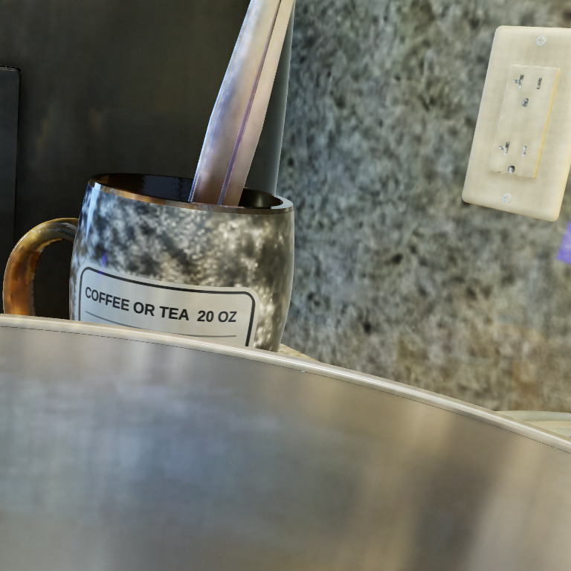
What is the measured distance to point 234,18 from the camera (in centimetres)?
44.9

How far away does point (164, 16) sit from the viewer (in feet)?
1.385

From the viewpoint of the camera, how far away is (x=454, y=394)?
524 mm

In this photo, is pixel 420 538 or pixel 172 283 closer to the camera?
pixel 420 538

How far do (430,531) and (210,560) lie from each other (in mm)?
37

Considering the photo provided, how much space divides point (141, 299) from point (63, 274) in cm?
17.5

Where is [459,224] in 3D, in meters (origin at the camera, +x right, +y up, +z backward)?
(0.118, 0.042, -0.514)

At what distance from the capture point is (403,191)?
54.7 cm

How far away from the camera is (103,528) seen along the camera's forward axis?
0.128m

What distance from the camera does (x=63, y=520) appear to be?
0.127m

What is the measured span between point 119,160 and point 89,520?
12.89 inches

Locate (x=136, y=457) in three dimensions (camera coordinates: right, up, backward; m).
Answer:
(-0.026, -0.029, -0.130)

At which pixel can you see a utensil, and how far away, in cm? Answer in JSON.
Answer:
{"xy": [262, 55], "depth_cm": 30.3}

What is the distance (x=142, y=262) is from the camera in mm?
270

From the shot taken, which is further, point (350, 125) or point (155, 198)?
point (350, 125)

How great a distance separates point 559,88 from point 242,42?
25.2 cm

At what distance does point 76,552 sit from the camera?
0.418 feet
